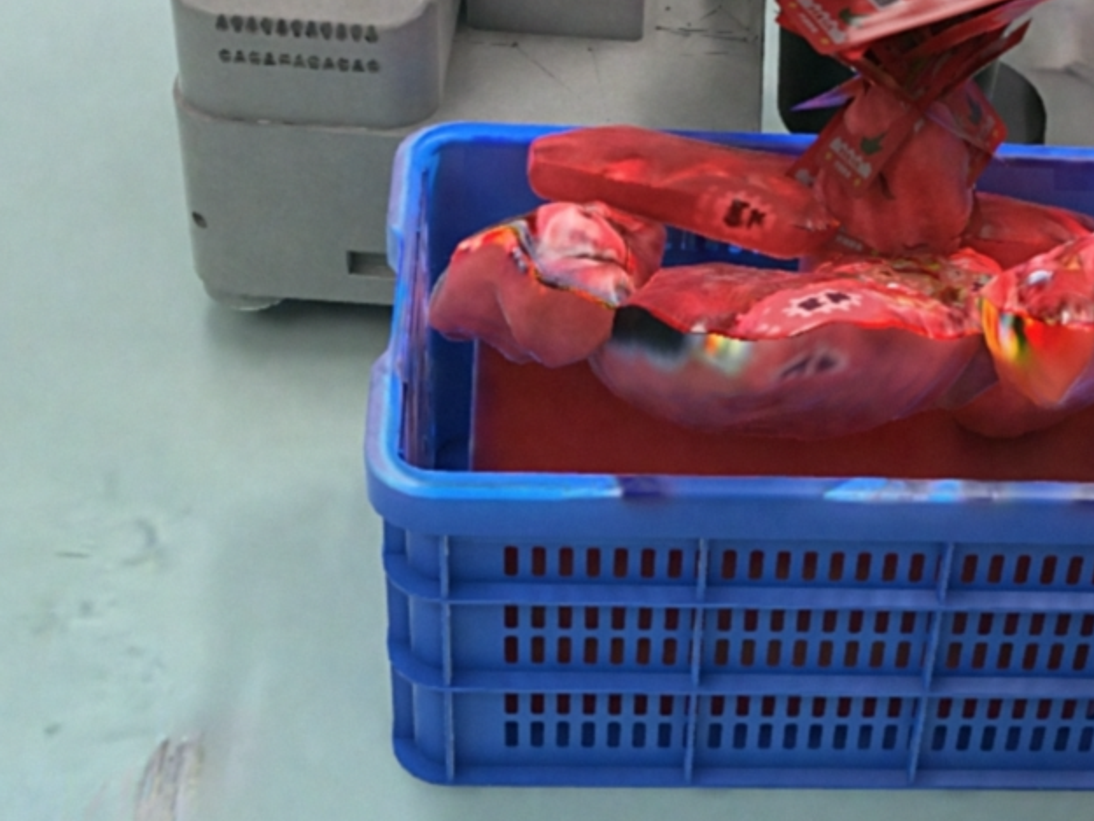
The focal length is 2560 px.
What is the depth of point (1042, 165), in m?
2.09
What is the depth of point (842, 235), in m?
1.99
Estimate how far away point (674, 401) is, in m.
1.80
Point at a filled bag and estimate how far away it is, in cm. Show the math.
Position in the image: (848, 329)
Opposite edges: (611, 337), (962, 371)
Apparent size = sqrt((962 - 611)^2 + (371 - 337)^2) = 353 px
Real size ≈ 25.7 cm
Depth = focal length * real size / apparent size = 2560 * 25.7 / 353 = 186.4 cm
